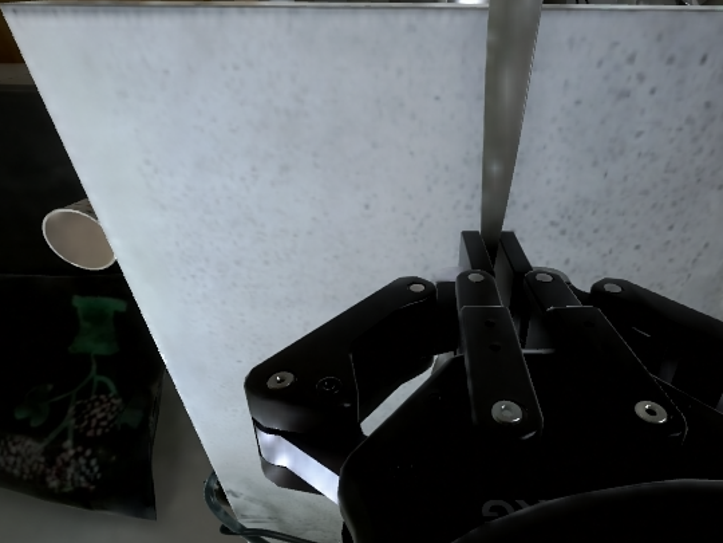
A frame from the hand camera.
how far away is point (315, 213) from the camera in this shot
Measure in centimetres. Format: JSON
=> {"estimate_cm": 24.4}
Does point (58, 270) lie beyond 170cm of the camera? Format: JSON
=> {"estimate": false}
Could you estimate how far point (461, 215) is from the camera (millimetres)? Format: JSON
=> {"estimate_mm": 234}
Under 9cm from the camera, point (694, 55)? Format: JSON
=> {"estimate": false}
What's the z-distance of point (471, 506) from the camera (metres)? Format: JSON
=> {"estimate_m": 0.064}
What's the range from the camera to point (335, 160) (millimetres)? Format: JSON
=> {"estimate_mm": 226}
